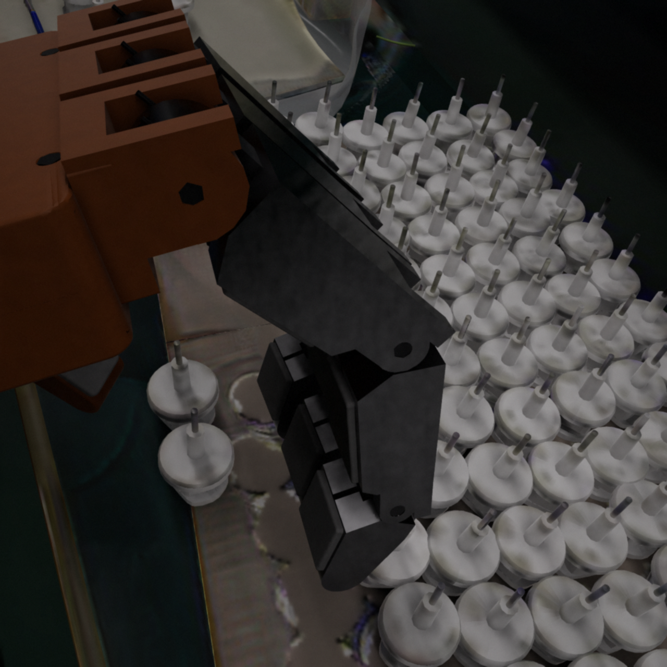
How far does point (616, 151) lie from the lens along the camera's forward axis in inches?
24.60

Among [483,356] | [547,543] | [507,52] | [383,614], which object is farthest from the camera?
[507,52]

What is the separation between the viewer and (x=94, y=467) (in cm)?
36.9

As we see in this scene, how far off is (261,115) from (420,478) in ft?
0.37

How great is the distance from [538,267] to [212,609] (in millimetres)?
285

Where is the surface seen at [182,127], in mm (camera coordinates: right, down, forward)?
(-28, -38, 135)

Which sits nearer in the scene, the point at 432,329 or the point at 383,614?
the point at 432,329

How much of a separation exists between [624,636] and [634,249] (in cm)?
31.0

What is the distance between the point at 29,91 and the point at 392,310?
0.10 m

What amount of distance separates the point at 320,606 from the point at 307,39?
19.43 inches

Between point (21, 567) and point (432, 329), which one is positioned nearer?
point (432, 329)

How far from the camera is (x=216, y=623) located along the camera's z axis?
1.072ft

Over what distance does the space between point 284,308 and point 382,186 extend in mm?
359

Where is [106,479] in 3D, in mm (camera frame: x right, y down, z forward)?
(-114, 73, 366)

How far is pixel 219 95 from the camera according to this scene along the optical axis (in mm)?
156

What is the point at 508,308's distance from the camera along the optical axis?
445 mm

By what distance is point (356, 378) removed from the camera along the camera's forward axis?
0.634 feet

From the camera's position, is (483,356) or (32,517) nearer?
(483,356)

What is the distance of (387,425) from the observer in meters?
0.20

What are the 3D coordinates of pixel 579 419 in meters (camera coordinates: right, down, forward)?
(0.135, 0.047, 0.401)

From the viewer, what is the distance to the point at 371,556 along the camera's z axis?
23.4cm

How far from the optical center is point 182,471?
0.34 metres

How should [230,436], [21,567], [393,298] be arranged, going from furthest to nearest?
[21,567] > [230,436] > [393,298]
